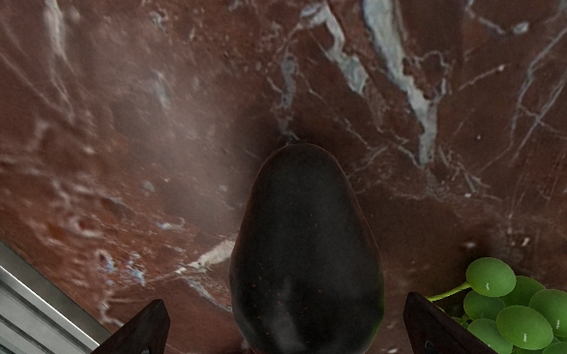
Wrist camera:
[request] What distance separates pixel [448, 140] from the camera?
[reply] Roughly 11.4 centimeters.
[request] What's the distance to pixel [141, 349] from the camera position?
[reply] Roughly 7.9 centimeters.
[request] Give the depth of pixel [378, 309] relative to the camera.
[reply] Roughly 8.8 centimeters.
